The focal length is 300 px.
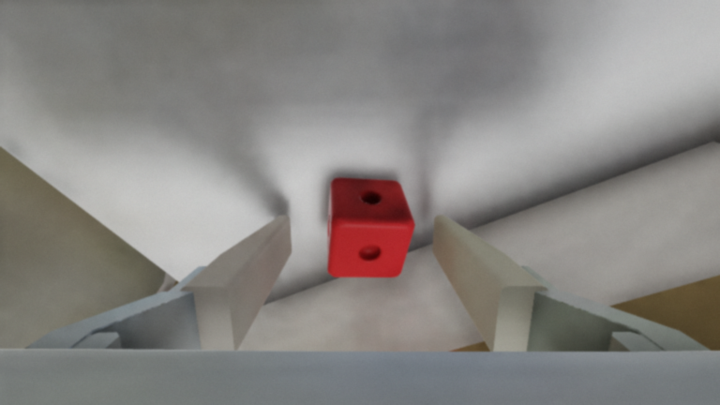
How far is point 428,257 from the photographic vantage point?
6.55 inches

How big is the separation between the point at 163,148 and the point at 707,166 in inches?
9.47

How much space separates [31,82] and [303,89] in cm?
9.5

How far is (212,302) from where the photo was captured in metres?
0.07

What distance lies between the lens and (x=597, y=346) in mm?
62

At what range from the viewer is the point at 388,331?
144 millimetres

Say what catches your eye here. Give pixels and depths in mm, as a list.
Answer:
- red block (384, 215): 119 mm

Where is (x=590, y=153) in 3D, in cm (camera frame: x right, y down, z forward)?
(11.0, -2.3, 14.5)

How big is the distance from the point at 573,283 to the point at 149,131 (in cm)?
18.3

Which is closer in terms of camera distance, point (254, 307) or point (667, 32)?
point (254, 307)

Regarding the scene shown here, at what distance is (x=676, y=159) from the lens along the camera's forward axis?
14.8 centimetres

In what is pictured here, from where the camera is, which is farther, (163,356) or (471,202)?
(471,202)

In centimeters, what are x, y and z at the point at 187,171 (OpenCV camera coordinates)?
(-7.5, -1.4, 13.3)

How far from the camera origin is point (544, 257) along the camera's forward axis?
13.9cm

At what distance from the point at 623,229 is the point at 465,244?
0.09 metres

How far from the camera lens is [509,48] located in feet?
0.37

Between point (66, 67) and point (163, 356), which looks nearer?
point (163, 356)

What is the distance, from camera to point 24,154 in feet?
0.40
